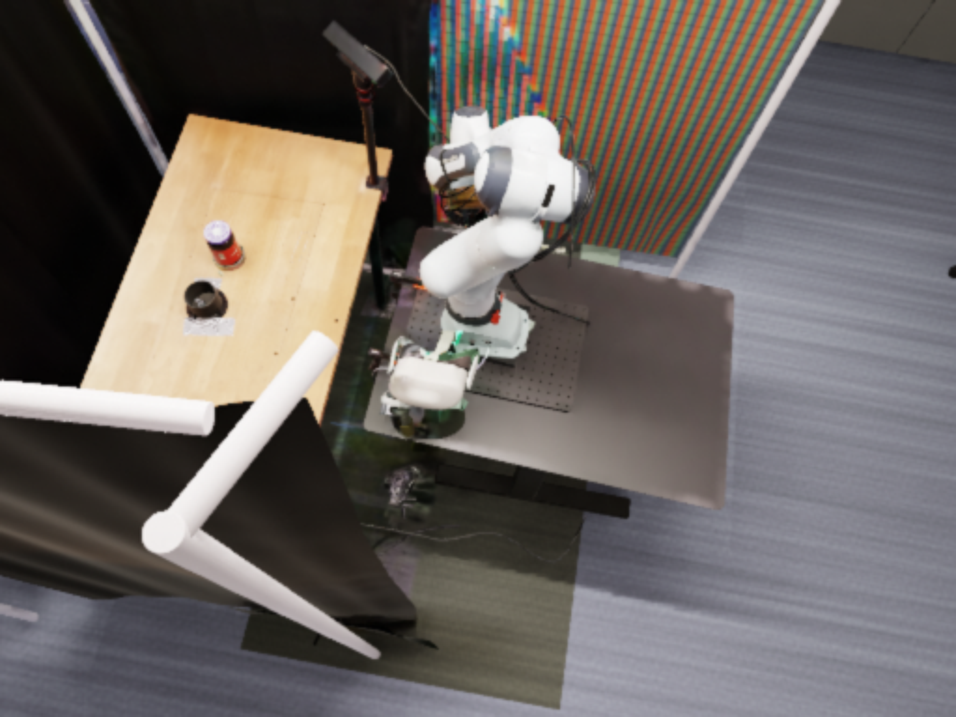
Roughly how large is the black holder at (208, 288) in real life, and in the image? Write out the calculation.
True size ≈ 10.2 cm
Opposite edges: (185, 299), (227, 299)
Size in pixels = 227 - 185 = 42 px
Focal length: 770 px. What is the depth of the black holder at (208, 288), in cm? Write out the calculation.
Distance = focal length × true size / size in pixels = 770 × 10.2 / 42 = 187.0 cm
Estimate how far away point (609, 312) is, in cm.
206.3
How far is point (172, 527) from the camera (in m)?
0.539
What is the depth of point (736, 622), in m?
2.581
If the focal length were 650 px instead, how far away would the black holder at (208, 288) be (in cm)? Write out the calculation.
Distance = focal length × true size / size in pixels = 650 × 10.2 / 42 = 157.9 cm
